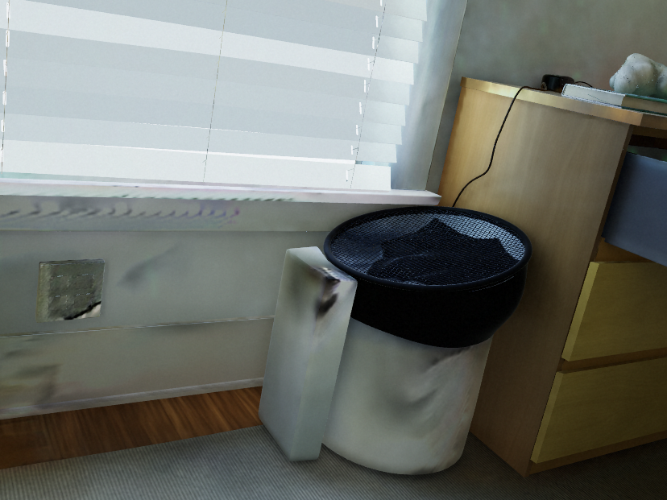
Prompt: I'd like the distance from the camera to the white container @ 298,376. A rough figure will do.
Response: The camera is separated from the white container @ 298,376 by 126 centimetres.

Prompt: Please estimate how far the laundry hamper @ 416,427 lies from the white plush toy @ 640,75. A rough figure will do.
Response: The distance of the laundry hamper @ 416,427 from the white plush toy @ 640,75 is about 80 centimetres.

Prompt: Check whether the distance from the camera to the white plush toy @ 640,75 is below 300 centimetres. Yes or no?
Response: yes

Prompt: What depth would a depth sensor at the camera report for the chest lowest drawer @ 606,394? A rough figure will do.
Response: The camera sees the chest lowest drawer @ 606,394 at a depth of 141 centimetres.

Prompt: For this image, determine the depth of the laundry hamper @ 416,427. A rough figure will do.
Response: From where the picture was taken, the laundry hamper @ 416,427 is about 128 centimetres away.

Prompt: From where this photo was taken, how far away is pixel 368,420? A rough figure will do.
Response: The scene depth at pixel 368,420 is 129 centimetres.

